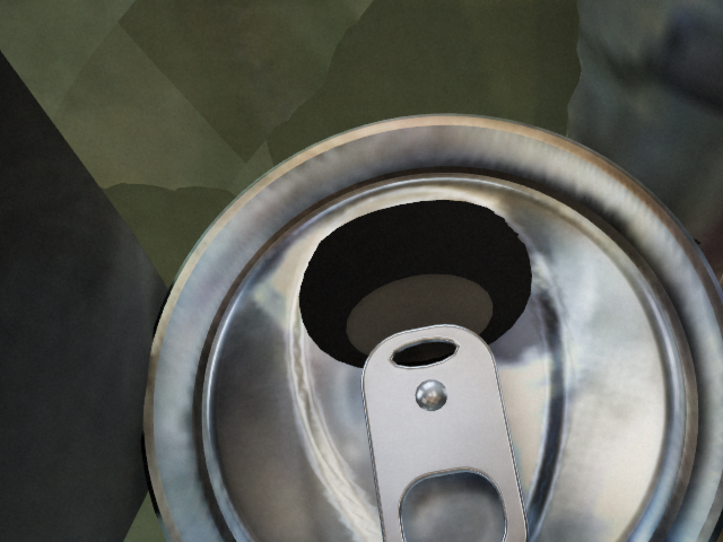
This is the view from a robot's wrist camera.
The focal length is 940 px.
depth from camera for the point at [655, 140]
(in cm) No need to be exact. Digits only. 13
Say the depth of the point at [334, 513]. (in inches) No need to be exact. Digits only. 3
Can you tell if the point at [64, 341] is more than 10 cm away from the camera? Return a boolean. False
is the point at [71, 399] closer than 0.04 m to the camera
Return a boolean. False
